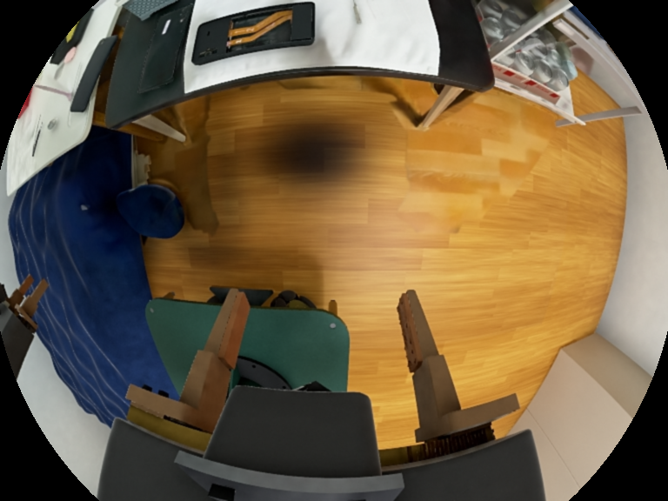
Prompt: Which is closer to the camera if you compare point x=274, y=323 and point x=265, y=112? Format: JSON
Response: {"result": "point x=274, y=323"}

Prompt: What's the depth to the drink can at x=537, y=75 (inches)? No need to be exact. Format: JSON
Response: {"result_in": 13}

Prompt: Along the viewing direction, how far away is the dark blue cushion at x=158, y=217 (inches)? No need to be exact. Format: JSON
Response: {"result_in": 21}

